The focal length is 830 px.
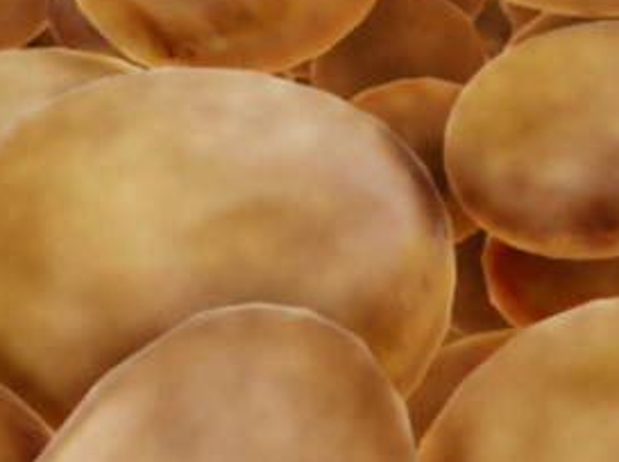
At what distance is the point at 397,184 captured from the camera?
11.7 centimetres

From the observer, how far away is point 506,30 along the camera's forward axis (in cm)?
23.6

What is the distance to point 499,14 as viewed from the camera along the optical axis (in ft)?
0.777

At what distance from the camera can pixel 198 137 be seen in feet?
0.374

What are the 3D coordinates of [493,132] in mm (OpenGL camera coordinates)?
(27, 14, -119)

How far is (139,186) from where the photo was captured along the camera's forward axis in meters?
0.111

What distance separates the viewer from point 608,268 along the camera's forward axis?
0.464 ft

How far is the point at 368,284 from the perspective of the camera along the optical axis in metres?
0.110

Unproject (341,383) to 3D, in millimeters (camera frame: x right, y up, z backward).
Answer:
(3, -14, -78)

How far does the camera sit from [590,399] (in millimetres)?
78

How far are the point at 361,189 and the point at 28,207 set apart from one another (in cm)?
4.2

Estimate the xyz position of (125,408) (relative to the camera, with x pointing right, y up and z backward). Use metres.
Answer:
(-0.015, -0.015, -0.078)

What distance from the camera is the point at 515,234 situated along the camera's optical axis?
0.123 meters
